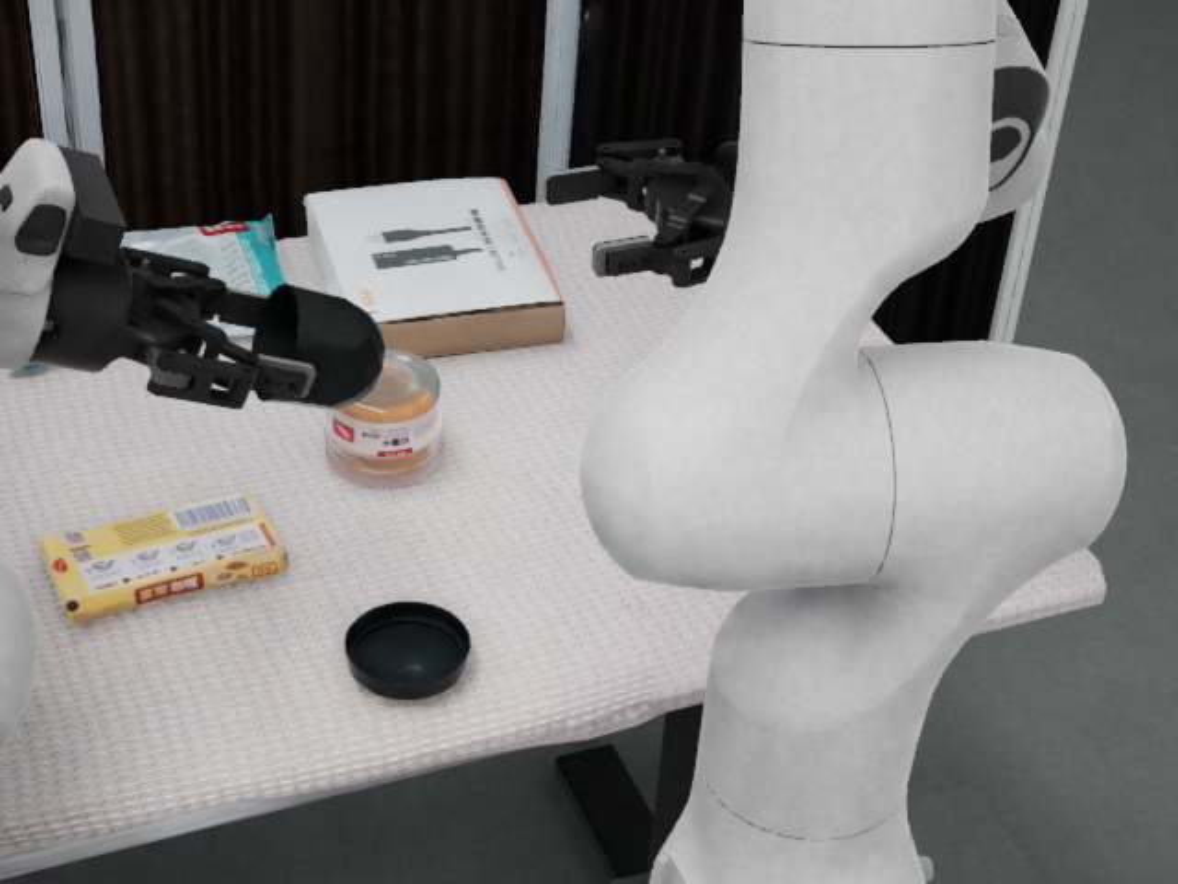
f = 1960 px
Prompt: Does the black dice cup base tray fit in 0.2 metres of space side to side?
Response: Yes

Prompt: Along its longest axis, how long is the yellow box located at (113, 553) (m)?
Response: 0.15 metres

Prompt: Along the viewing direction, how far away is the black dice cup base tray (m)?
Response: 1.26 metres

